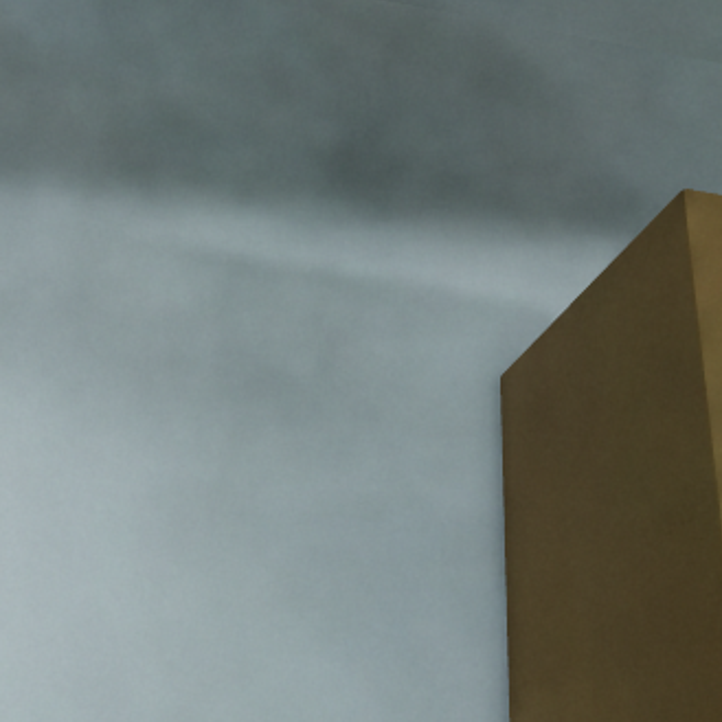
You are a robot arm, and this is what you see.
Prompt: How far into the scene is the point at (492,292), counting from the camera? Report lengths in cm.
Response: 105.3

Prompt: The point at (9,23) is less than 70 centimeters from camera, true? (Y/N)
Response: N

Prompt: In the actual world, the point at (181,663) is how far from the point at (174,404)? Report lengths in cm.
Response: 19.1

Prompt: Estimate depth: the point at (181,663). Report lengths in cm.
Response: 85.5

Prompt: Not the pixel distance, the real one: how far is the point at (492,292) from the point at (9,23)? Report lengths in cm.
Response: 47.4

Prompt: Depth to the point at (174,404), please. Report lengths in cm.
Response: 93.0

